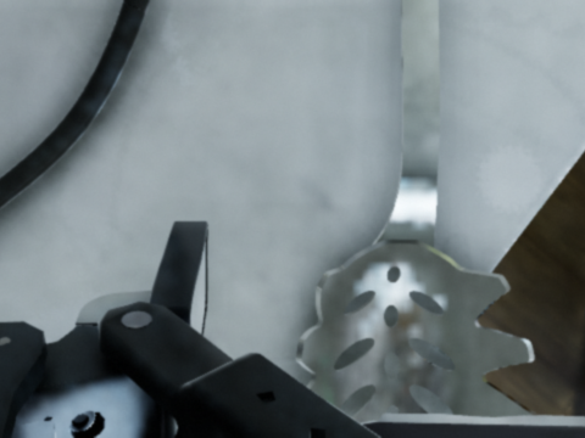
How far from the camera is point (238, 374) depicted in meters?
0.093

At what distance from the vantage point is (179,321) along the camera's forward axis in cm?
11.1

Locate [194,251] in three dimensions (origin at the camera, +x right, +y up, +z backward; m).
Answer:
(-0.019, -0.006, -0.138)

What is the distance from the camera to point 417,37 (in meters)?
0.186

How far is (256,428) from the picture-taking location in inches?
3.29

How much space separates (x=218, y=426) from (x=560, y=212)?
115.0cm

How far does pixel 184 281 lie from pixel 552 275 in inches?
43.82

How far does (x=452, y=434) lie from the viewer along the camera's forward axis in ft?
0.312

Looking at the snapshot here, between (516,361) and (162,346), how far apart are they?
0.113m

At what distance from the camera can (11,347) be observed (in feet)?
0.338

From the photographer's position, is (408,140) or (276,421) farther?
(408,140)

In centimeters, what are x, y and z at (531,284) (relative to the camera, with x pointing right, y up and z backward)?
(37.7, -10.3, -114.9)

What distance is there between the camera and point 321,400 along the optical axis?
8.9 centimetres

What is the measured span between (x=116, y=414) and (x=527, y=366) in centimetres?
112.8

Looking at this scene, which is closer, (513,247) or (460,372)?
(460,372)

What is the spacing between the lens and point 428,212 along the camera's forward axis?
0.615ft

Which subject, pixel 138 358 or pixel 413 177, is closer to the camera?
pixel 138 358
